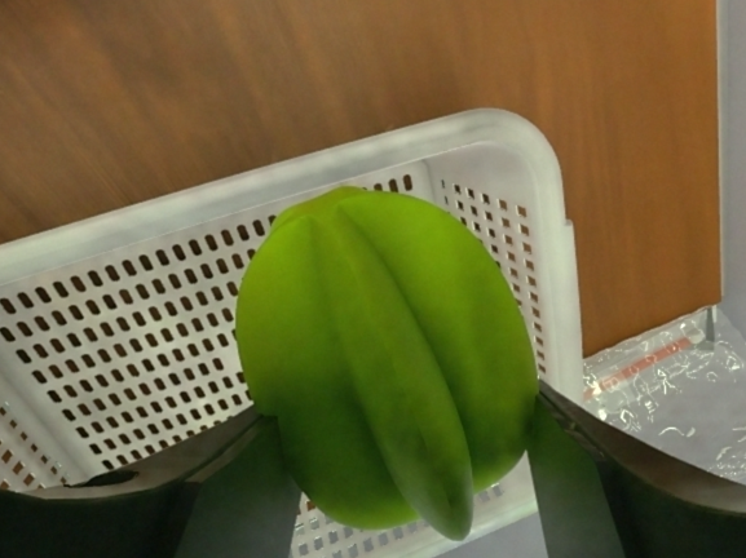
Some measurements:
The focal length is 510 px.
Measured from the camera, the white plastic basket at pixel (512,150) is 22.6 cm away.
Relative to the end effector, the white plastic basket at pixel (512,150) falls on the right.
